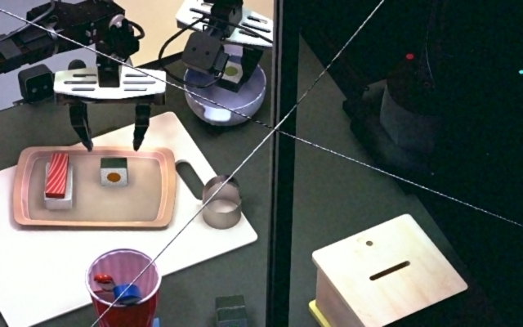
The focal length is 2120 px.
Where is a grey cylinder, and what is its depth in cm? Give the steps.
Position in the image: (230, 218)
Edges: (210, 226), (241, 193)
Size in the image = √((241 - 210)² + (226 - 193)²) = 45 px
Real size ≈ 6.1 cm
Depth = focal length · real size / size in the image = 2120 · 6.1 / 45 = 287.4 cm
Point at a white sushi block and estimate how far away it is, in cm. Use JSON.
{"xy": [50, 203], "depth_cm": 292.4}
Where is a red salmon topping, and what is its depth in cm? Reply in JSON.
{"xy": [57, 177], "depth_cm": 293.1}
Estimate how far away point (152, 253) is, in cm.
288.6
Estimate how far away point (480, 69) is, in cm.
304.4
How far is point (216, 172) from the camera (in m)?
3.00
